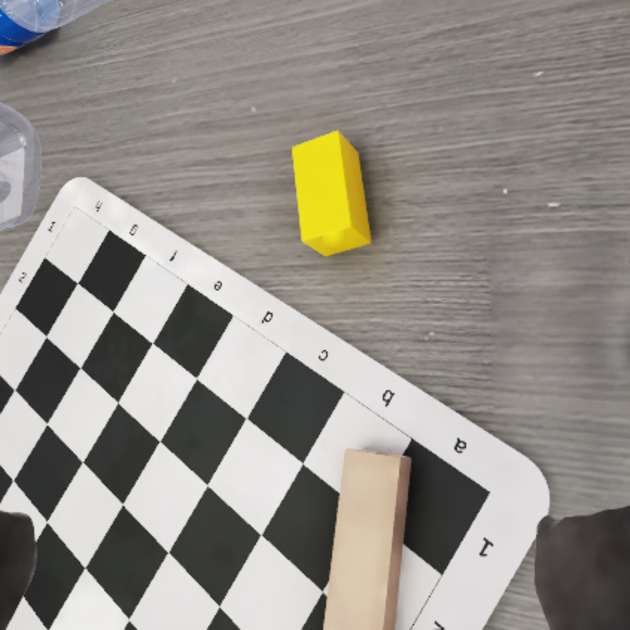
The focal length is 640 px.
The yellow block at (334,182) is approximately 3 centimetres in width.
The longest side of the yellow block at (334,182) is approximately 6 centimetres.
